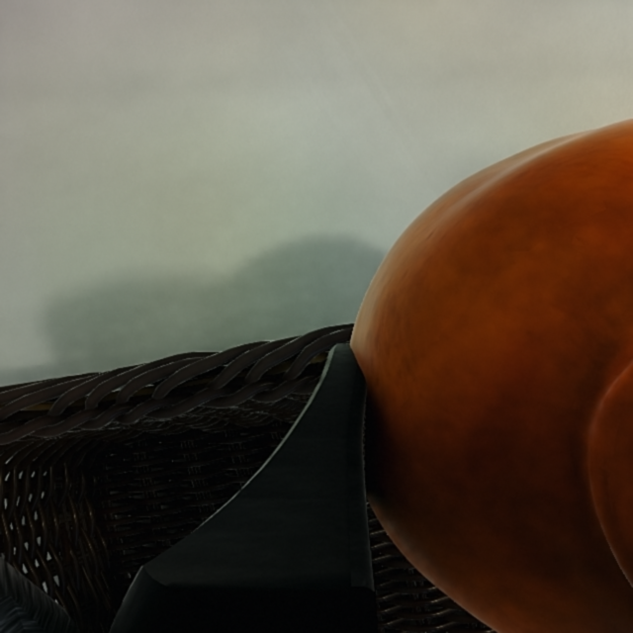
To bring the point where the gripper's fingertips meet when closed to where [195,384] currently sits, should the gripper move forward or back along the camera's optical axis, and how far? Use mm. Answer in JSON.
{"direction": "forward", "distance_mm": 66}

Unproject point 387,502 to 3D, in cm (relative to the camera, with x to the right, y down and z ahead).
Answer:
(1.1, 3.0, 10.6)

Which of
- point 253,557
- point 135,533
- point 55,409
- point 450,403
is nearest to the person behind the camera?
point 253,557

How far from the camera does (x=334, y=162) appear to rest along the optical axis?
0.875ft

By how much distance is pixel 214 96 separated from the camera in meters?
0.27

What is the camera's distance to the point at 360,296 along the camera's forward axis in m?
0.27

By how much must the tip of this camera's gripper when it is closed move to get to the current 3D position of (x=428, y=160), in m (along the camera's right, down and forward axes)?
(-0.004, -0.074, 0.135)

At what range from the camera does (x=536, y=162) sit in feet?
0.29

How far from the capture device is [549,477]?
0.08m

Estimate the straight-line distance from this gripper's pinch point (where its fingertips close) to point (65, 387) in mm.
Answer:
142

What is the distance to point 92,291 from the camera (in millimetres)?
296

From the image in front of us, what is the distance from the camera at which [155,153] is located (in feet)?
0.92

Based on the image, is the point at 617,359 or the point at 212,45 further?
the point at 212,45

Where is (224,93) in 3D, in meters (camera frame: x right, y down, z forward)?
(-0.038, -0.093, 0.272)

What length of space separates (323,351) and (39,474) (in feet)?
0.51

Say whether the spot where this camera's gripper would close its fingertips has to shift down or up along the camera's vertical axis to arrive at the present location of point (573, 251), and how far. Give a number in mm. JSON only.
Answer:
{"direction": "up", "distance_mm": 20}

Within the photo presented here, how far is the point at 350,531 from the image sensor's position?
0.219 feet

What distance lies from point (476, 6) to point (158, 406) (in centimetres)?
18.8

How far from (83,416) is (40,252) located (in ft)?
0.43

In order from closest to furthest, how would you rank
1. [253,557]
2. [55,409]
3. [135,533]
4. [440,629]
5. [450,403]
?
[253,557] → [450,403] → [55,409] → [440,629] → [135,533]

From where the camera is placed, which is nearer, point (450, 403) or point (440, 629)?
point (450, 403)

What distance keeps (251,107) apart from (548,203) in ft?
0.69

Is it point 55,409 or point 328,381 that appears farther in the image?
point 55,409

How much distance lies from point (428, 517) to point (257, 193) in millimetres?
200

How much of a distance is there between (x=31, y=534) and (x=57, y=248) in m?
0.12

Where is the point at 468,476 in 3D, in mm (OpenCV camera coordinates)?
(21, 22, 89)

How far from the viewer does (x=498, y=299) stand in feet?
0.27
